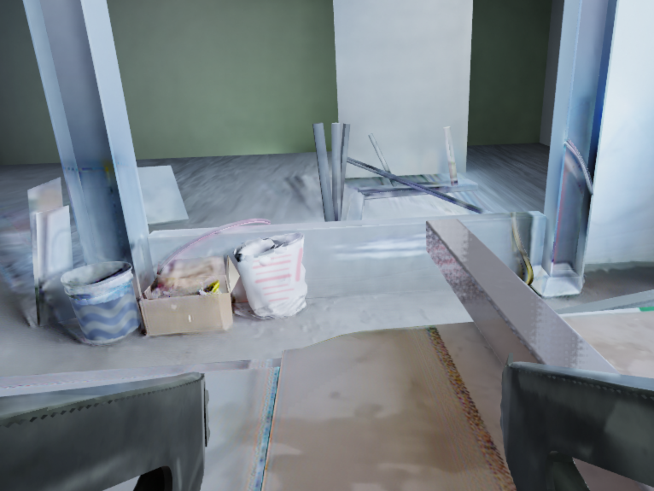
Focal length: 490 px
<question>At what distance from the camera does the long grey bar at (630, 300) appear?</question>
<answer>1.430 m.</answer>
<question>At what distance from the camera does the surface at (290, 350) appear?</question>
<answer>0.512 m.</answer>
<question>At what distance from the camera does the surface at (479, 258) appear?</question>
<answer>0.584 m.</answer>
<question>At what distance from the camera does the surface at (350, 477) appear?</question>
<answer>0.343 m.</answer>
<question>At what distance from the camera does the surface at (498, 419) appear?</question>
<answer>0.387 m.</answer>
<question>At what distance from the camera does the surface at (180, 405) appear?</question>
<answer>0.069 m.</answer>
